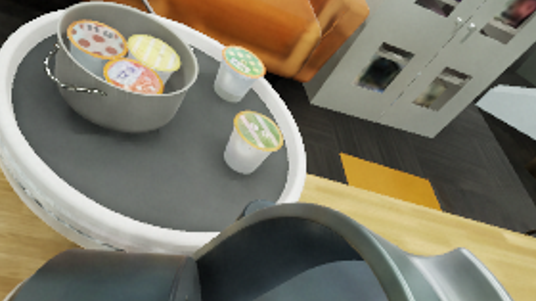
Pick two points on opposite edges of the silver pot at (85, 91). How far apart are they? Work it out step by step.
Real size ≈ 12.2 cm
Edge pixels: (57, 36), (183, 99)
Size in pixels = sqrt((183 - 57)^2 + (99 - 36)^2) = 141 px
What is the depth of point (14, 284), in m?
0.470
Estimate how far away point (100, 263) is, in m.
0.113
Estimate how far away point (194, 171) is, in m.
0.410
